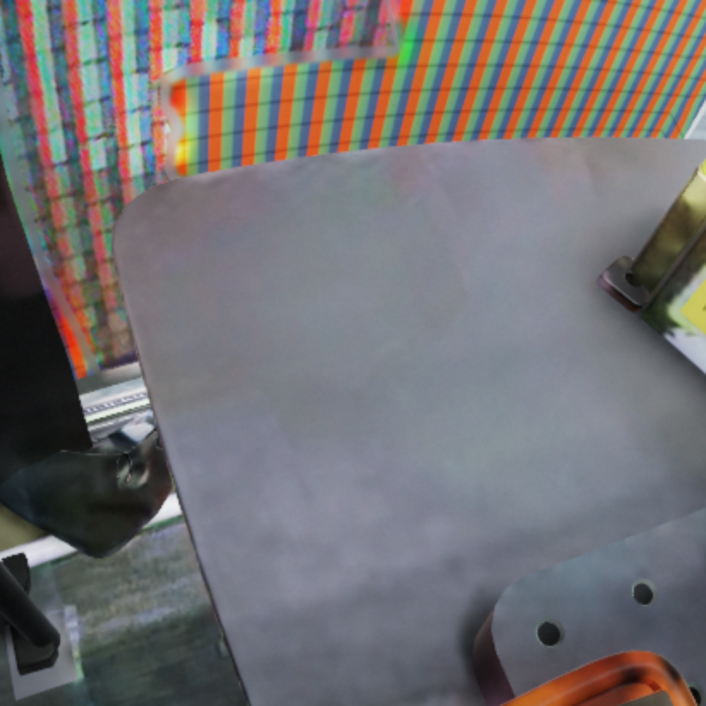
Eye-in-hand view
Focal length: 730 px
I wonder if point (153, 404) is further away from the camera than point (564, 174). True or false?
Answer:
false
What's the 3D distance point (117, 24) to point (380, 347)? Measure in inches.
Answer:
23.4
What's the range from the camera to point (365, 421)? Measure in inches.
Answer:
6.7
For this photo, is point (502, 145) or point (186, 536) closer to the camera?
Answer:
point (502, 145)
